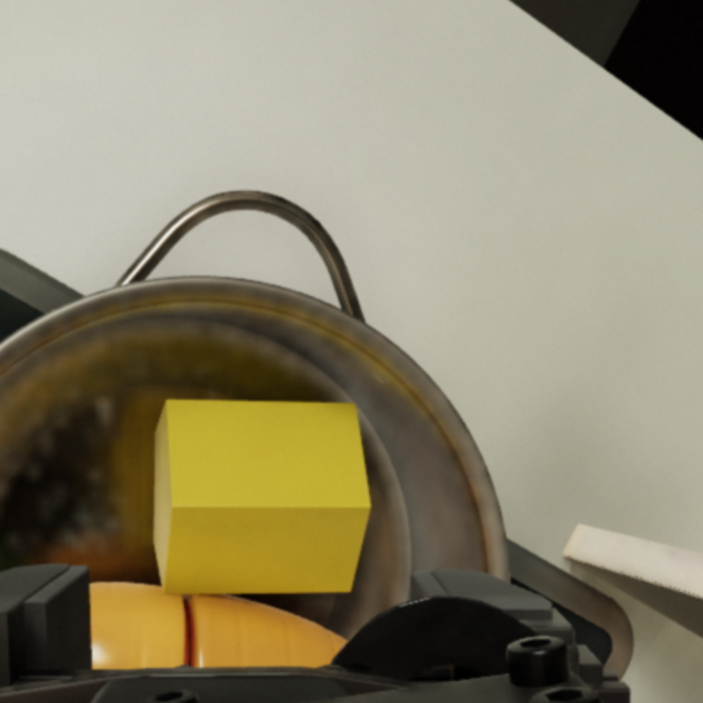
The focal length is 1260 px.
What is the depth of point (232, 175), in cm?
28.4
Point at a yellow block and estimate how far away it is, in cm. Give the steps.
Location: (220, 522)
Edge pixels: (154, 497), (370, 497)
Apparent span = 370 - 154 = 216 px
Actual span ≈ 4.6 cm
Depth = focal length · actual span / apparent span = 1260 · 4.6 / 216 = 26.8 cm
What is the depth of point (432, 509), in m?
0.274
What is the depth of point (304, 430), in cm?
25.8
